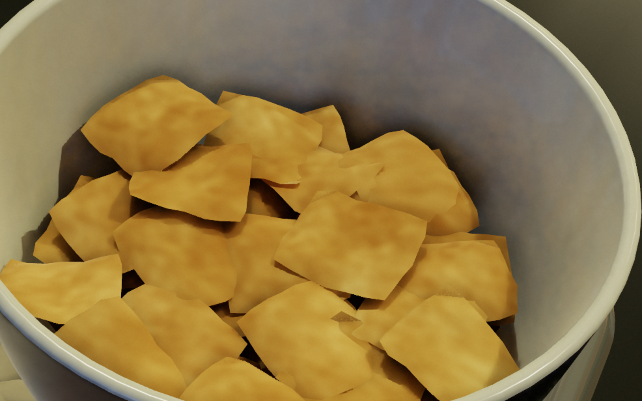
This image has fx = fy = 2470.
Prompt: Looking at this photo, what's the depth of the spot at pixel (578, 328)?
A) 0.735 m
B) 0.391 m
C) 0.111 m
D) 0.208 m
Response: B) 0.391 m

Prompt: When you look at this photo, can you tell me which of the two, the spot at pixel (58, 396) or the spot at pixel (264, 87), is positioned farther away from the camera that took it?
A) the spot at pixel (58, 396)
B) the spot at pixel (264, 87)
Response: B) the spot at pixel (264, 87)

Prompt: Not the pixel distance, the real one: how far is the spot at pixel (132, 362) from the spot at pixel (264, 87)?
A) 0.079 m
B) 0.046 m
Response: A) 0.079 m

